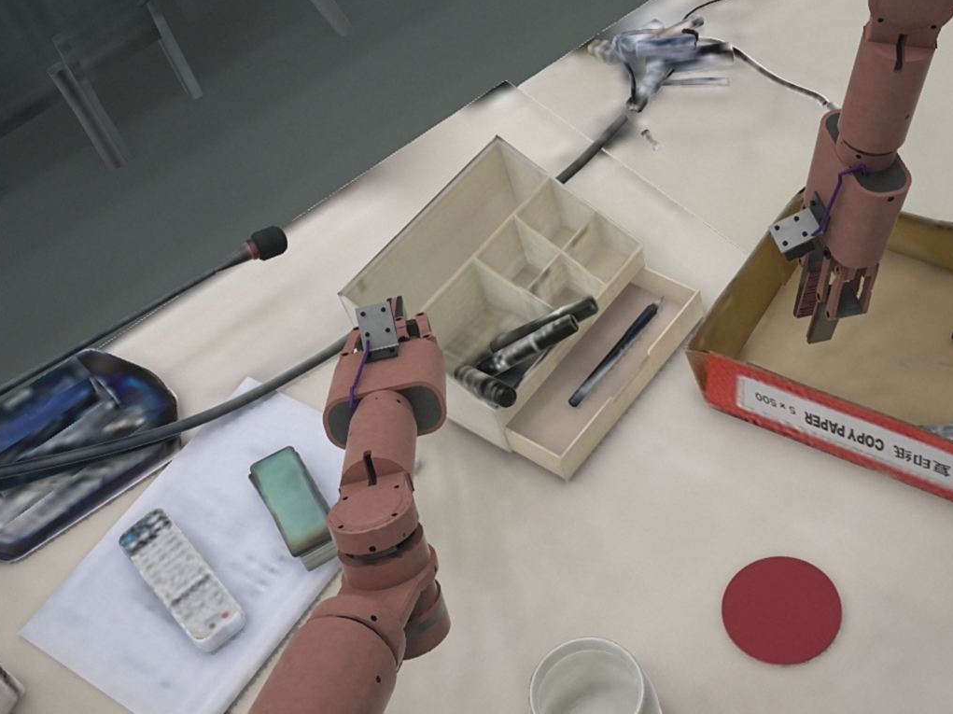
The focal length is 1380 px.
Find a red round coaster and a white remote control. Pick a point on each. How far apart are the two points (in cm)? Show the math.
Red round coaster: pixel (791, 591), depth ≈ 105.8 cm
White remote control: pixel (200, 614), depth ≈ 110.6 cm
Gap in the image plane ≈ 46.7 cm
Depth gap = 110.6 − 105.8 = 4.8 cm
Total distance = √(gap in the image plane² + depth gap²) = √(46.7² + 4.8²) = 46.9 cm
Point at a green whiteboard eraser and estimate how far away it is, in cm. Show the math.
Location: (280, 473)
Edges: (274, 521), (322, 494)
Apparent span = √((322 − 274)² + (521 − 494)²) = 55 px
Actual span ≈ 4.6 cm
Depth = focal length × actual span / apparent span = 1380 × 4.6 / 55 = 115.4 cm
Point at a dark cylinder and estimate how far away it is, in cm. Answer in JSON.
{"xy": [494, 363], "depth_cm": 118.7}
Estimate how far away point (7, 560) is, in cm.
120.0
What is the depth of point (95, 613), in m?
1.152
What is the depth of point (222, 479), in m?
1.224
